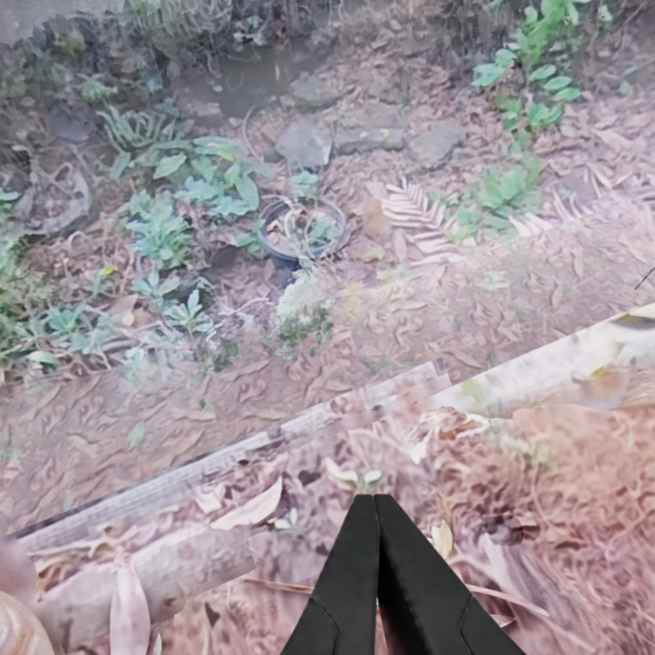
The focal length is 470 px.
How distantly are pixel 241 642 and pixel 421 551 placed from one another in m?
0.235

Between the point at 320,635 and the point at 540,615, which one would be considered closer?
the point at 320,635

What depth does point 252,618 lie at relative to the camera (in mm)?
271

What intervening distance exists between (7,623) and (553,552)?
0.326 meters

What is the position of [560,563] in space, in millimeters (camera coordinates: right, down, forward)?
(145, 147, 293)

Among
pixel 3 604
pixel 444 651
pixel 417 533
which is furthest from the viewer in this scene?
pixel 3 604

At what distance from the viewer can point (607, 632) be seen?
9.15 inches

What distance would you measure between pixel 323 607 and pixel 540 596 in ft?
0.789

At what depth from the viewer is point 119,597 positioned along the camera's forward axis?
0.313 meters

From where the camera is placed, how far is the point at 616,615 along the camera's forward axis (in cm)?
24.8

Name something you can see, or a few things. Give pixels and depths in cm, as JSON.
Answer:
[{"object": "dried leaf", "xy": [444, 537], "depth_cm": 29.9}, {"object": "dry twig", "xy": [247, 583], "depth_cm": 29.8}, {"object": "pale purple leaf", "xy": [125, 642], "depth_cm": 29.5}]

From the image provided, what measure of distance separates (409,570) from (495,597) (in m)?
0.223

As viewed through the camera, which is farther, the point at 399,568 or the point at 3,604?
the point at 3,604

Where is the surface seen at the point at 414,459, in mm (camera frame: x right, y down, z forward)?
(63, 96, 340)

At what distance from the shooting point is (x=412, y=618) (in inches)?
2.90

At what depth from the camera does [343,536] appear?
0.300 feet

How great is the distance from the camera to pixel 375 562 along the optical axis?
84mm

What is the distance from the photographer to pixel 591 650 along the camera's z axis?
0.736 feet
